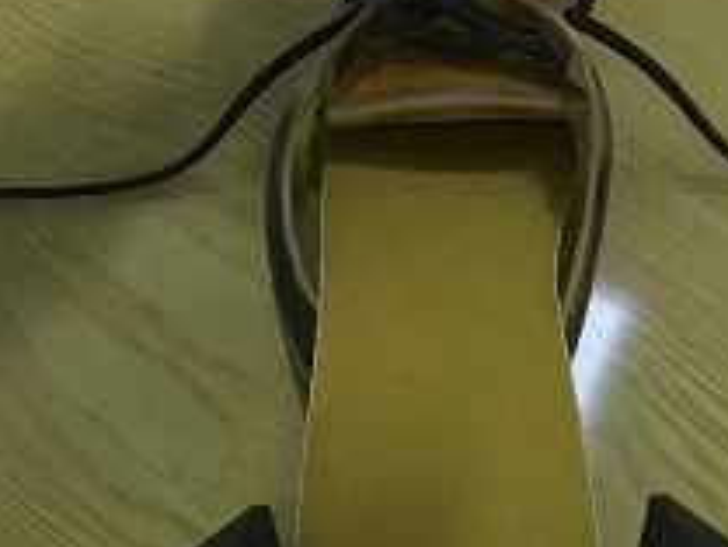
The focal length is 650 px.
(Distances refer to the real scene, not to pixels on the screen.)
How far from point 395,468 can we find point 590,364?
0.397 feet

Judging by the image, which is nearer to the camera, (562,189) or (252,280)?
(562,189)

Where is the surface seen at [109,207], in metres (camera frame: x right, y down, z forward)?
(-0.105, -0.029, 0.254)

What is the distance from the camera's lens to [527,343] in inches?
5.08

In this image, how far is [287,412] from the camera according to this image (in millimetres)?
220

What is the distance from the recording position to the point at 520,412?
0.382 feet

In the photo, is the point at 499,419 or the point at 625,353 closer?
the point at 499,419

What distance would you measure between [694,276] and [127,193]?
8.73 inches

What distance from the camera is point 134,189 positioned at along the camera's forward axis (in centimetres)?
25.4

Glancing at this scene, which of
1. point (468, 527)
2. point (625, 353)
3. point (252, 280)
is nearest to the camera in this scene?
point (468, 527)

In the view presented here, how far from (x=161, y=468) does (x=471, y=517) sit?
0.155 m

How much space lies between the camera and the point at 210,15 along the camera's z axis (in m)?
0.272

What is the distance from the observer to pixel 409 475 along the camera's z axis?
0.109 metres

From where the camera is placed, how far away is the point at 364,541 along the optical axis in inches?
3.97

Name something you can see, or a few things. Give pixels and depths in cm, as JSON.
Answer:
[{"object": "yellow insole", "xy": [471, 374], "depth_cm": 12.5}]

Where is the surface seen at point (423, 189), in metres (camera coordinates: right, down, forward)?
(0.016, -0.023, 0.175)

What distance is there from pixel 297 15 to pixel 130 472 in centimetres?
19.6

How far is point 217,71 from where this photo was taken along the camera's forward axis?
26.2 centimetres
